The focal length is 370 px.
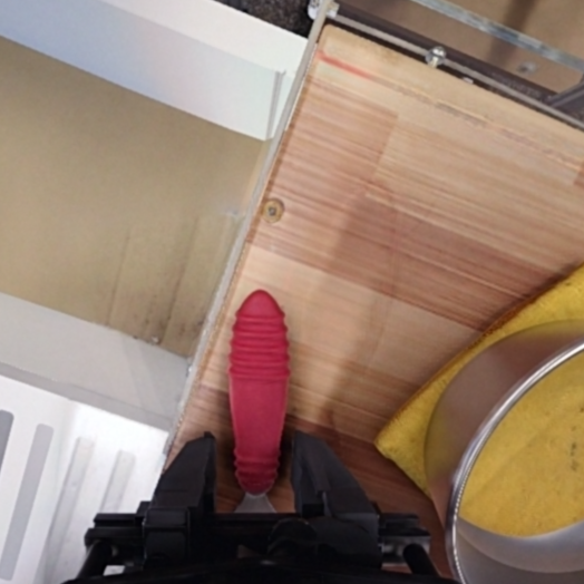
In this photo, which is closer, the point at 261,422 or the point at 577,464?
the point at 261,422

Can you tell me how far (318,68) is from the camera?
5.56 inches

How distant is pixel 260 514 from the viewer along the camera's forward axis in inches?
4.21

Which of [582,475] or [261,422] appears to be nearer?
[261,422]

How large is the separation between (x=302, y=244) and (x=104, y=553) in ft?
0.388

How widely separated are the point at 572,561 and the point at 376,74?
198mm

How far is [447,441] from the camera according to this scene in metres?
0.122

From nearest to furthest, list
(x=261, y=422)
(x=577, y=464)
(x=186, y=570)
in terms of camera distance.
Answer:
(x=186, y=570), (x=261, y=422), (x=577, y=464)

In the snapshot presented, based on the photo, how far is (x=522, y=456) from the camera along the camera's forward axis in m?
0.154

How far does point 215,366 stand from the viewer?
0.483 ft

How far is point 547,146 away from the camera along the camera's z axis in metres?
0.154

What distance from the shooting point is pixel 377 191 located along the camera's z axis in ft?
0.486

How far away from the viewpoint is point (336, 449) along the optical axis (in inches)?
6.20

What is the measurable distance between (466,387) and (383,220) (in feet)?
0.215

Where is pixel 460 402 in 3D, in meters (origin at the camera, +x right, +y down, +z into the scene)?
(0.053, 0.037, 0.126)

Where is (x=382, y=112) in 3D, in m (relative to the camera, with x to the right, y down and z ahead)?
(0.030, -0.062, 0.145)

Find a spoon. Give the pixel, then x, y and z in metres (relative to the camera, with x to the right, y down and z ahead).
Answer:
(264, 404), at (-0.011, 0.043, 0.136)

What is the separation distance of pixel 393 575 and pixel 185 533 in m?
0.053
